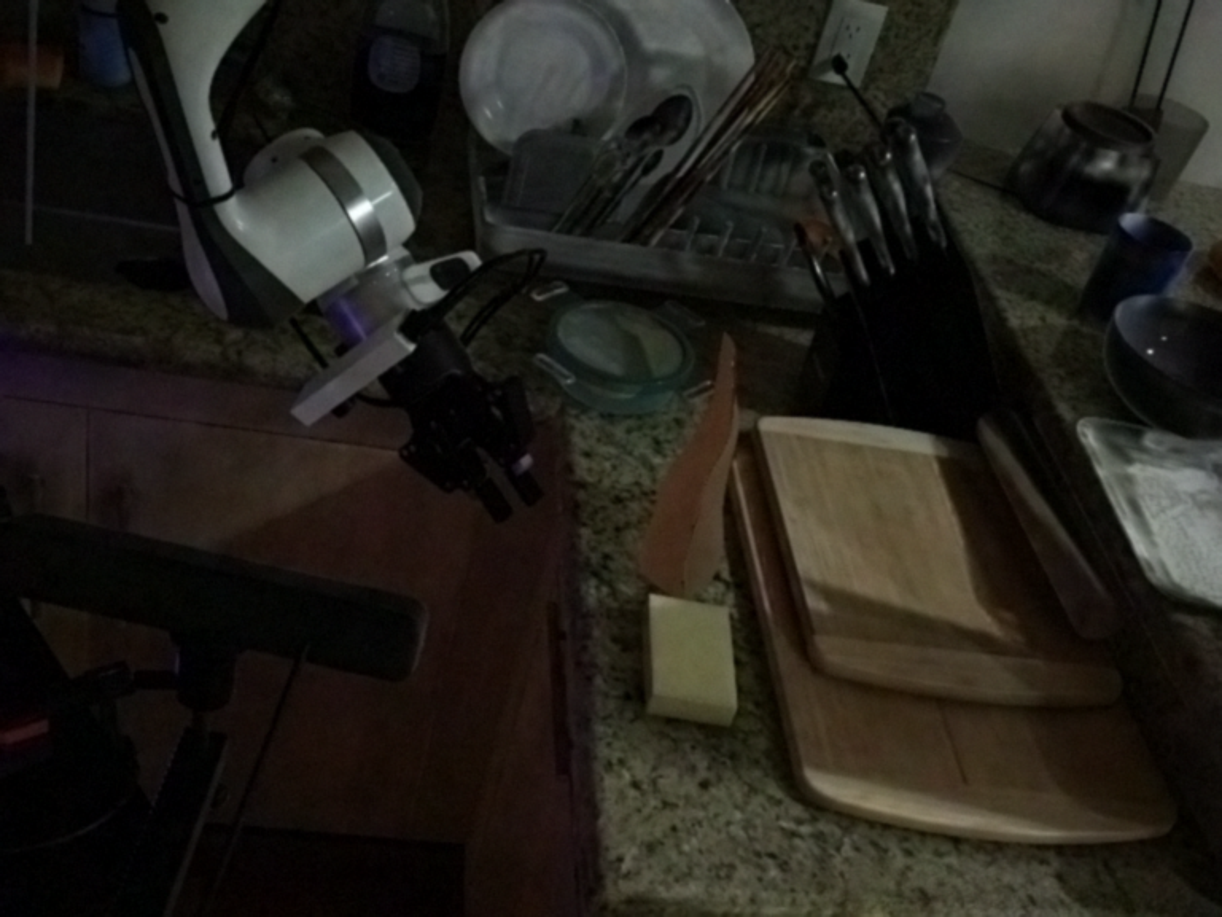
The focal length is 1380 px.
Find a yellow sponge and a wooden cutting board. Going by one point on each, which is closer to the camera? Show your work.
Yellow sponge: at (678, 663), depth ≈ 108.7 cm
Wooden cutting board: at (858, 538), depth ≈ 125.3 cm
Compare the depths: 108.7 < 125.3
Closer to the camera: yellow sponge
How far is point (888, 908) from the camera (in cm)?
97.7
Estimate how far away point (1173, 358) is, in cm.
147.2
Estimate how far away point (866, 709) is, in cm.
110.6
